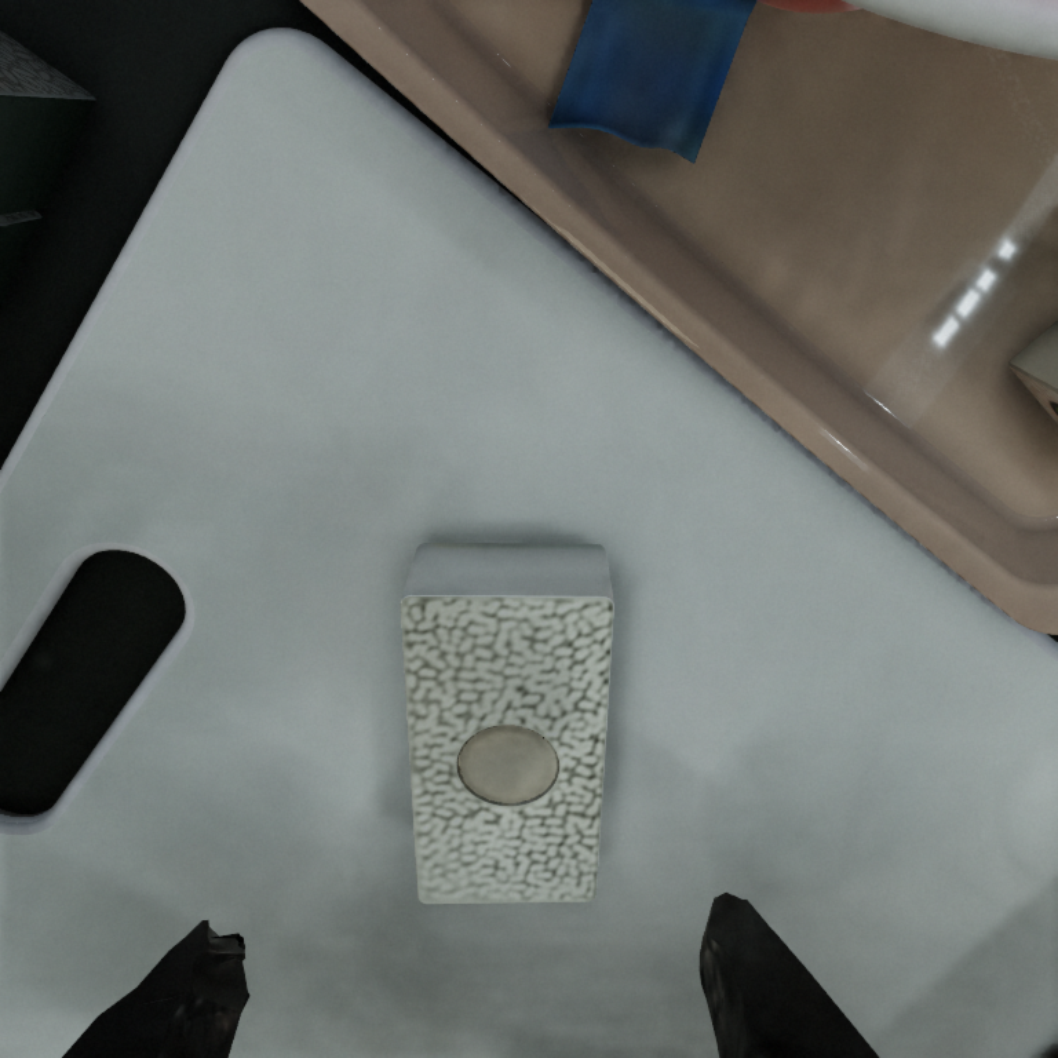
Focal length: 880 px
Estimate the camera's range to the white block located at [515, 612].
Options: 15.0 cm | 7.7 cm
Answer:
15.0 cm
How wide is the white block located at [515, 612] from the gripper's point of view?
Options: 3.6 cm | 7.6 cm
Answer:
3.6 cm
